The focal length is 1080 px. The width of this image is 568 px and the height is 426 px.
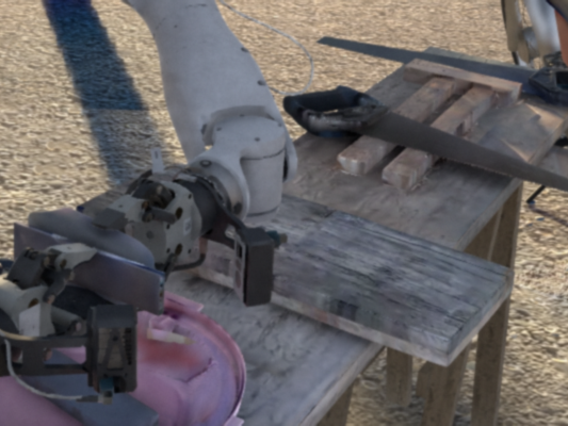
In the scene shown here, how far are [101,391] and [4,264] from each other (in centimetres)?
195.5

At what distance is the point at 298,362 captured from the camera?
1.114m

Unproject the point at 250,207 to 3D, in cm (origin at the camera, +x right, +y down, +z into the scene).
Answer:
(-3.5, -0.6, 113.7)

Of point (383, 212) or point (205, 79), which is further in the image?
point (383, 212)

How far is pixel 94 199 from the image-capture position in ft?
4.353

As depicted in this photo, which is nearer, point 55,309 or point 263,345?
point 55,309

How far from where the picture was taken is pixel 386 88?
5.975 feet

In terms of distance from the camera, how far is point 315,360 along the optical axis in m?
1.119

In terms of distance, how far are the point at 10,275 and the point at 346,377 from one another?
0.397 metres

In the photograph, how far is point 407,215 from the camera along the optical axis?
1.418 metres

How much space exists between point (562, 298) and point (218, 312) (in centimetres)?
172.9

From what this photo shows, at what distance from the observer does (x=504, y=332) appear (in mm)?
2034

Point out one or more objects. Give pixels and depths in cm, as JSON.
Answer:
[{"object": "black handled handsaw", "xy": [553, 77], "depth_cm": 185.1}, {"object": "grey whetstone", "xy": [69, 225], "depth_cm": 95.0}]

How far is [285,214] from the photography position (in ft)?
4.361

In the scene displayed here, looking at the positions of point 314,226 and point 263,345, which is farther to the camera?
point 314,226

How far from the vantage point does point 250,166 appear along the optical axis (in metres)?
1.115

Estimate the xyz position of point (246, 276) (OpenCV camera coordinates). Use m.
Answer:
(-0.034, 0.058, 0.994)

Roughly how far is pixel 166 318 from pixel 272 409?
15.0cm
